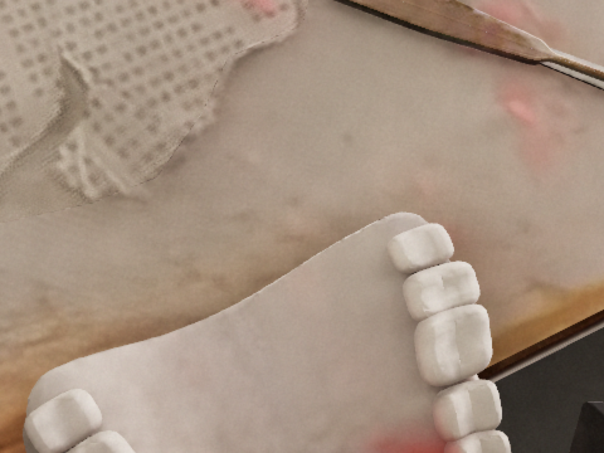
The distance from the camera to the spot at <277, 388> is 13.1 cm.
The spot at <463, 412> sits 11.3 cm from the camera.
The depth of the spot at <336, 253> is 13.1 cm.
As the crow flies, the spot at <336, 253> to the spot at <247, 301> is 1.8 cm.
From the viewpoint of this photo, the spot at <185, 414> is 12.4 cm away.
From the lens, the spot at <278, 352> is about 13.2 cm away.
